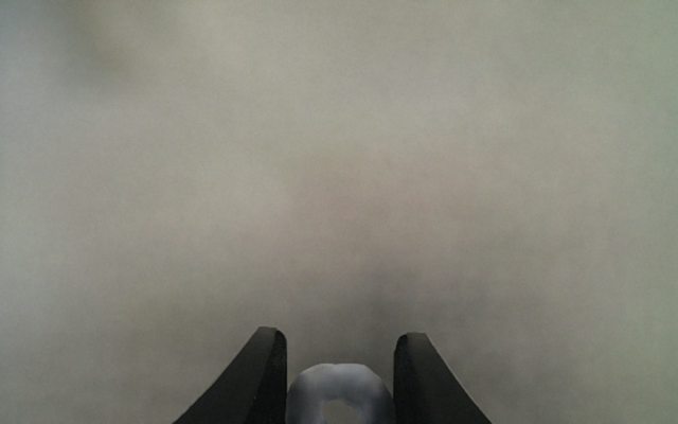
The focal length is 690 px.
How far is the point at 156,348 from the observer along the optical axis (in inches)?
7.19

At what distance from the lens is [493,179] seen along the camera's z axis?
218 millimetres

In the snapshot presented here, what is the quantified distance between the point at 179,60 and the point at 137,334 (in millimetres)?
74

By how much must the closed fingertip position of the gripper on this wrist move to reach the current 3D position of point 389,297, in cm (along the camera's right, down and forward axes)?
(1.5, -0.4, 8.1)

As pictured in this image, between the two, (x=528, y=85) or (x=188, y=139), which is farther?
(x=528, y=85)

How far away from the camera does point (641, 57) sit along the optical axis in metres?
0.239

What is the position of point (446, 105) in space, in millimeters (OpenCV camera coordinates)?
(33, -33, 214)

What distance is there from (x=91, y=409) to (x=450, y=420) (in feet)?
0.392

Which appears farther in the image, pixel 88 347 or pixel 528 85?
pixel 528 85

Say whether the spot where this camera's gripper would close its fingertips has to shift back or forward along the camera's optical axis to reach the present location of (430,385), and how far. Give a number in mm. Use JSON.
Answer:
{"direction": "back", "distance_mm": 25}

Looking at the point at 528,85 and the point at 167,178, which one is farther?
the point at 528,85

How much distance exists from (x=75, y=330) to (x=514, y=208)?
0.134 m

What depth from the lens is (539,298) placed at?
8.75 inches

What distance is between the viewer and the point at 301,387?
0.361 ft

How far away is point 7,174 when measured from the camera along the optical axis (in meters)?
0.172

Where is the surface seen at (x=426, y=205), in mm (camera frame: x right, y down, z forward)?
(27, -2, 210)

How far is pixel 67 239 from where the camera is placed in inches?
6.95

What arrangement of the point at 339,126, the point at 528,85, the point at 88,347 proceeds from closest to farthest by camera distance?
1. the point at 88,347
2. the point at 339,126
3. the point at 528,85

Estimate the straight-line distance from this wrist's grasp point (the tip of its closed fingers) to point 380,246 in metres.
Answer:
0.084

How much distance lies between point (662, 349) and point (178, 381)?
0.163 meters

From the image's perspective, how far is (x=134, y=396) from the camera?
180mm

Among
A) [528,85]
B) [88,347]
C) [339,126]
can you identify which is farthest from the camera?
[528,85]

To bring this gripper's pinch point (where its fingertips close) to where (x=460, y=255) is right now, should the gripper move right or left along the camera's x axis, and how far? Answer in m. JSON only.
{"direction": "right", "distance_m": 0.037}

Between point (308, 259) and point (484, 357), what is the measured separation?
6.5 centimetres

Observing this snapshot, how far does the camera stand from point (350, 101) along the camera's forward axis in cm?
20.3

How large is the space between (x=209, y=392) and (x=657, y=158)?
198 mm

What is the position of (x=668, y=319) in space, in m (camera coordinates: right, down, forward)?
(0.114, 0.037, 0.239)
